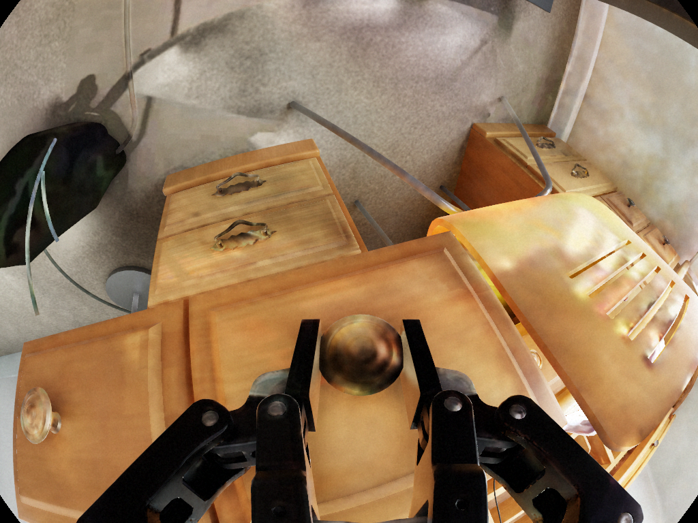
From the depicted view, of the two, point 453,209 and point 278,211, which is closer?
point 453,209

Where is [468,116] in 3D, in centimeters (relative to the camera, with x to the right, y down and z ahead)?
(35.8, -43.4, 74.3)

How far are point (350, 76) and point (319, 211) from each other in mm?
353

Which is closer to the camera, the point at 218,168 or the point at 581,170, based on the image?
the point at 218,168

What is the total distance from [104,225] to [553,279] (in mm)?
983

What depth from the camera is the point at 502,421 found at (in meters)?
0.061

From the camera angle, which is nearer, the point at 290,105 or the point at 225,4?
the point at 225,4

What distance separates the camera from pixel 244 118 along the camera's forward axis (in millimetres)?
568

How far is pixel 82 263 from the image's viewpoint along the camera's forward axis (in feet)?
2.132

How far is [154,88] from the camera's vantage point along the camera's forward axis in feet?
1.414

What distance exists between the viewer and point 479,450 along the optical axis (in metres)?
0.065

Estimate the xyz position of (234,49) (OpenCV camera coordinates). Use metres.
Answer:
(-0.231, -0.427, 0.440)

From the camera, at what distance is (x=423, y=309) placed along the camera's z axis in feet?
0.458

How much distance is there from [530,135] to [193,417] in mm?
1069

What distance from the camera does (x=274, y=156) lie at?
0.608 metres

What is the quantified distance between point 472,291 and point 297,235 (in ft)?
1.113

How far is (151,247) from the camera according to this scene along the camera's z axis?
2.385 ft
